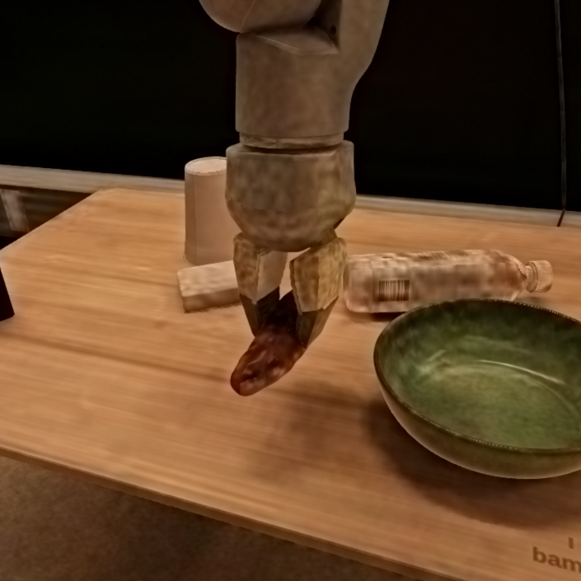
Operator: Compute the depth of the dark red chili pepper at (274,351) in camera coordinates.
Robot: I'd say 17.9 in.
Operator: How far into the scene is the green bowl at (447,395), counting from the camera?
Robot: Close to 20.9 in.
Operator: Quick check: how far is point (282,491) from the dark red chili pepper at (274,351)?
Robot: Straight line: 4.3 in.
Operator: Please tell me the depth of the hanging cord at (564,198) as seen from the camera.
Robot: It's 38.3 in away.
Operator: Is point (498,562) nearer to the camera than point (142,285), or the other way round?
Robot: I'd say point (498,562).
